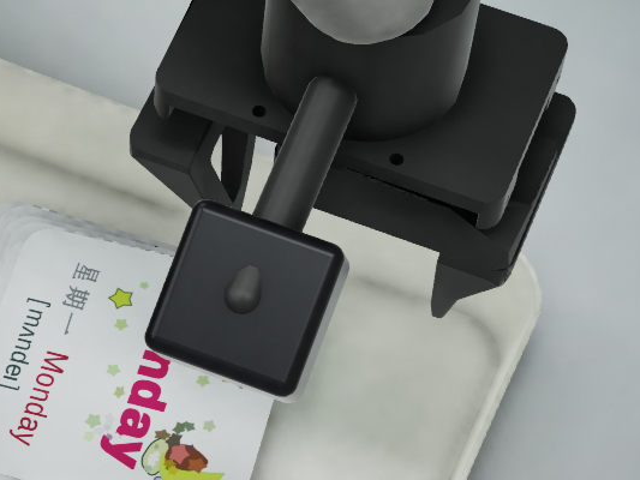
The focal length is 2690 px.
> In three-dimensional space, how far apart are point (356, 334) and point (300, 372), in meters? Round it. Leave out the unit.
0.25
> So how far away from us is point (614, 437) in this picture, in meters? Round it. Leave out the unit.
0.92
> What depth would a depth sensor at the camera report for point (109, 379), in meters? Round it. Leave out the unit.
0.90
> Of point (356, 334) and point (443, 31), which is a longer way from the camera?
point (356, 334)
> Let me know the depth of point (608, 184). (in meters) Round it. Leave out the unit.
0.98
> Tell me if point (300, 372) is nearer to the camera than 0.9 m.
Yep
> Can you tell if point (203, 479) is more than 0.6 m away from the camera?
Yep
